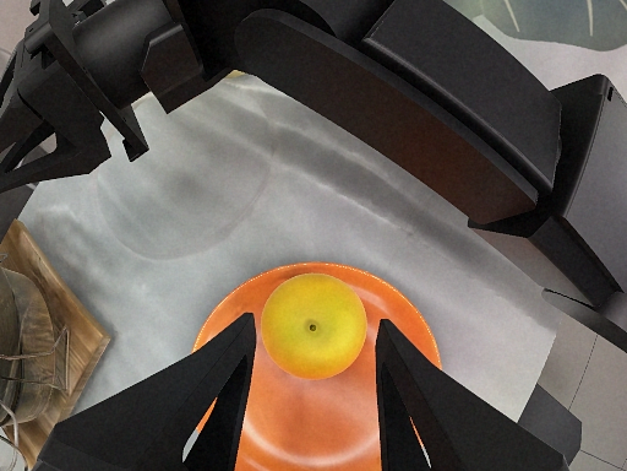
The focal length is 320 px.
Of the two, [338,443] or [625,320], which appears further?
[338,443]

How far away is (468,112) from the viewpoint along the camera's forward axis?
104 mm

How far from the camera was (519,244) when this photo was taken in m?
0.13

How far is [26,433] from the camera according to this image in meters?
0.19

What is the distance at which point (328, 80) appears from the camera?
12.0 centimetres

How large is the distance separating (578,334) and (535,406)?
51.3cm

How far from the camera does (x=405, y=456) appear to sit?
7.6 centimetres

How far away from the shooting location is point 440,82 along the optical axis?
10.2 cm

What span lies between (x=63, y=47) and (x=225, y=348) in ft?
0.42

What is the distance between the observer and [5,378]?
132 millimetres

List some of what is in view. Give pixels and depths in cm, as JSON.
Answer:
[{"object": "metal stove bowl", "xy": [33, 317], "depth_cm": 20.1}]

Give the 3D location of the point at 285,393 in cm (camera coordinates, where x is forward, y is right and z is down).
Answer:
(23.4, -2.2, 12.5)

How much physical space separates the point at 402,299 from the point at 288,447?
0.496ft

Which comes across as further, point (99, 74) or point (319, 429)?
point (319, 429)

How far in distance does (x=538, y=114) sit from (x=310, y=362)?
187 millimetres

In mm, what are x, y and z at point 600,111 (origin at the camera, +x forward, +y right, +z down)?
(99, 135, -58)

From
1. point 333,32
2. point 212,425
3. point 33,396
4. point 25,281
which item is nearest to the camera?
point 212,425

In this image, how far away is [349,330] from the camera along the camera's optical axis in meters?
0.20
